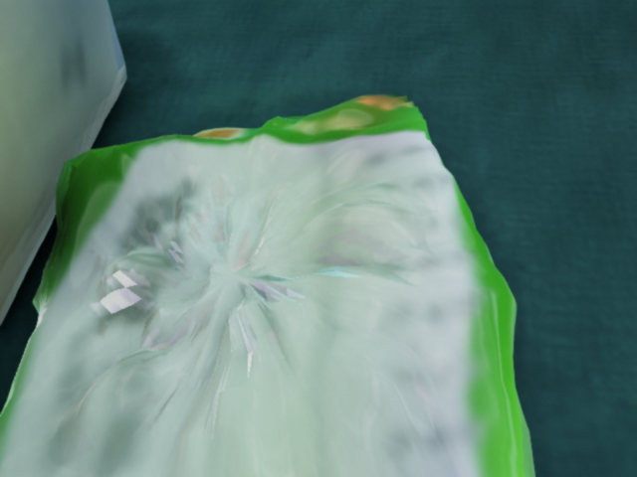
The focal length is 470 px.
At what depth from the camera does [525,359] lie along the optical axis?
109mm

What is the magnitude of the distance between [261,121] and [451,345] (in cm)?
11.0

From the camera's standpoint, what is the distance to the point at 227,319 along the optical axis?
0.262 feet

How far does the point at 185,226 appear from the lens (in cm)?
9.1

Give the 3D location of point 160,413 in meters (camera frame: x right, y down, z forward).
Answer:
(-0.024, 0.027, 0.073)

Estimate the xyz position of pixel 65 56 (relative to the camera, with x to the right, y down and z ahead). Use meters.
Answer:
(-0.069, -0.050, 0.130)

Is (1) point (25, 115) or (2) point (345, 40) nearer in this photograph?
(1) point (25, 115)

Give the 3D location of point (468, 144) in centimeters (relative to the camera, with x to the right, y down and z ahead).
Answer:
(4.6, -2.9, 14.4)

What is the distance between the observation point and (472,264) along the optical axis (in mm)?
79

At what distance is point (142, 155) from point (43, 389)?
0.172 feet

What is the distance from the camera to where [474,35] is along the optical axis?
6.72 inches

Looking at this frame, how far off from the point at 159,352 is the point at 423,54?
139 millimetres

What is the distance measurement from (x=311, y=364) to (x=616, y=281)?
0.286 feet

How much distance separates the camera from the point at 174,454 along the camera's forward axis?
6.9 centimetres

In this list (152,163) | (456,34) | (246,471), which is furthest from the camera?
(456,34)

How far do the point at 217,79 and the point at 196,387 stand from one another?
0.129m

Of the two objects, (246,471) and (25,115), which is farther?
(25,115)

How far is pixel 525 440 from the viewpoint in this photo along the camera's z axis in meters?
0.066

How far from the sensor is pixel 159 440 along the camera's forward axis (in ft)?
0.233

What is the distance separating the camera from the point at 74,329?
8.9 cm

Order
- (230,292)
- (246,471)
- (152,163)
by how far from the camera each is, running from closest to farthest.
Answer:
(246,471) → (230,292) → (152,163)

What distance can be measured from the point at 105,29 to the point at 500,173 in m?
0.129

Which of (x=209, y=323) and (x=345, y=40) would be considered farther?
(x=345, y=40)
